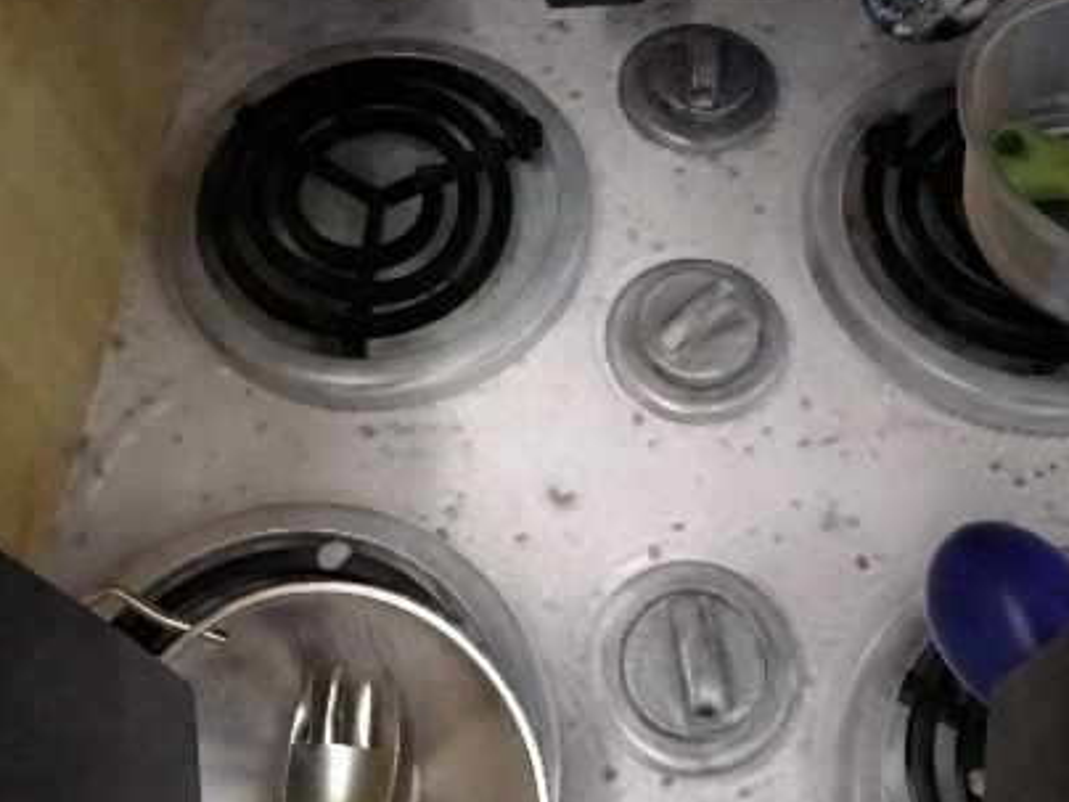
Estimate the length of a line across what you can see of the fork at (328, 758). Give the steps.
Real size ~ 2.5 cm
Endpoints: (286, 758), (396, 758)
Size in the image = 396 - 286 = 110 px
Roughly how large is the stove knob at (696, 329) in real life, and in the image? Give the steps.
Real size ~ 3.6 cm
Endpoints: (635, 329), (758, 329)
Size in the image = 758 - 635 = 123 px
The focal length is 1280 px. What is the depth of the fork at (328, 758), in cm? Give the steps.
Depth = focal length * real size / size in the image = 1280 * 2.5 / 110 = 29.1 cm
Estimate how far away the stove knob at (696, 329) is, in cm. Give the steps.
Depth = focal length * real size / size in the image = 1280 * 3.6 / 123 = 37.5 cm
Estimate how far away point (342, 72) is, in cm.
42.0
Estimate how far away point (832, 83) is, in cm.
44.1
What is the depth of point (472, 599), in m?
0.33
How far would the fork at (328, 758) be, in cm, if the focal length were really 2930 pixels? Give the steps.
Depth = focal length * real size / size in the image = 2930 * 2.5 / 110 = 66.6 cm
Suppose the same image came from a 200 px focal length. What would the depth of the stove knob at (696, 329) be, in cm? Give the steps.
Depth = focal length * real size / size in the image = 200 * 3.6 / 123 = 5.9 cm
